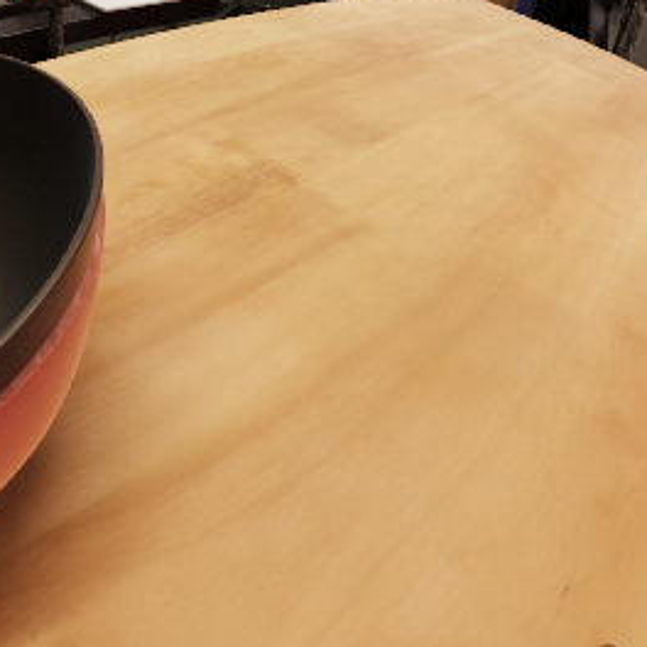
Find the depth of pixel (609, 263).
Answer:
Approximately 281 mm.
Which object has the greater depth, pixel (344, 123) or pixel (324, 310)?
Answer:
Pixel (344, 123).
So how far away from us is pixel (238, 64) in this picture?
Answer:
Approximately 378 mm.
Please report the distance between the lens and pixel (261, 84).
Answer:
Approximately 359 mm.
